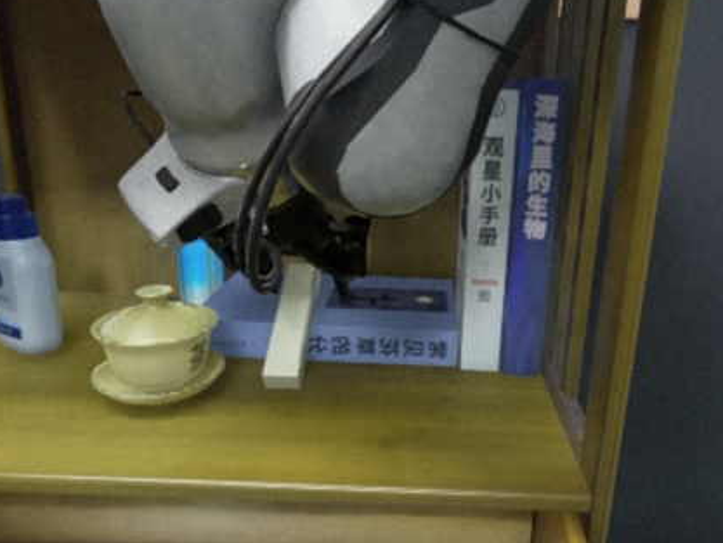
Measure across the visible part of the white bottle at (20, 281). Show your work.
Actual size ≈ 10.4 cm
Edges: (15, 241), (30, 353)
Apparent size = sqrt((30 - 15)^2 + (353 - 241)^2) = 113 px
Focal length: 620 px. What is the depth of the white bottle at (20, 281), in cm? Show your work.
Distance = focal length * actual size / apparent size = 620 * 10.4 / 113 = 57.1 cm
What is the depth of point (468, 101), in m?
0.29
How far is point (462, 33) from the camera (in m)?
0.26
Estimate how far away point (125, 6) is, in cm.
29.6
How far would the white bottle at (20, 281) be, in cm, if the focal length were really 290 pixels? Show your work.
Distance = focal length * actual size / apparent size = 290 * 10.4 / 113 = 26.7 cm
